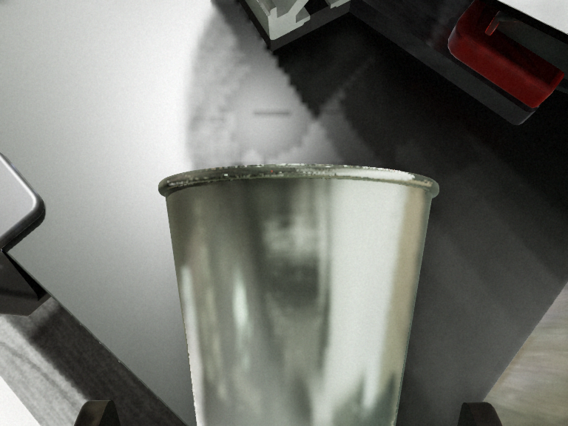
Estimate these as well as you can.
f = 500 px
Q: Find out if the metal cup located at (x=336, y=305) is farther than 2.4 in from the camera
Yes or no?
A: Yes
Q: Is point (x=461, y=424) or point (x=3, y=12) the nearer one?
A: Point (x=461, y=424)
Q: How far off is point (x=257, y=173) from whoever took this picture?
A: ~3.7 in
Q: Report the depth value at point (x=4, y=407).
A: ~39.2 in
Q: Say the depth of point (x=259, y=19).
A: ~6.5 in
